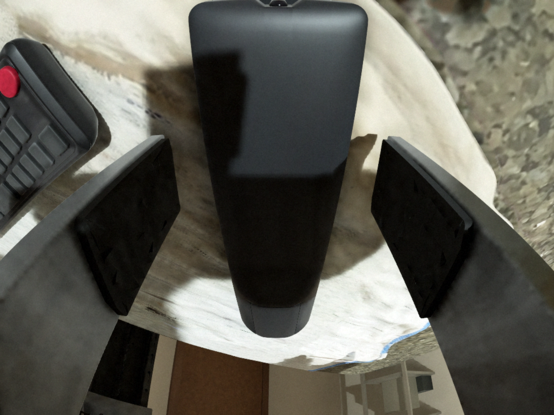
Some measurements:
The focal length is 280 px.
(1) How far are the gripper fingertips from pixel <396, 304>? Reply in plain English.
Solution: The distance from the fingertips to pixel <396, 304> is 15.0 cm.
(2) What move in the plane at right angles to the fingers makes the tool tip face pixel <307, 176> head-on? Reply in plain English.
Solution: For the TCP to aim directly at pixel <307, 176>, the required in-plane correction is 1.0 cm right and 0.3 cm down.
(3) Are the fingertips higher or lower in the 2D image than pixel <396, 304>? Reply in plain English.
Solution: In the 2D image, the fingertips appear higher than pixel <396, 304>.
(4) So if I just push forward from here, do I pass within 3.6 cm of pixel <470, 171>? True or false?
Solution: False
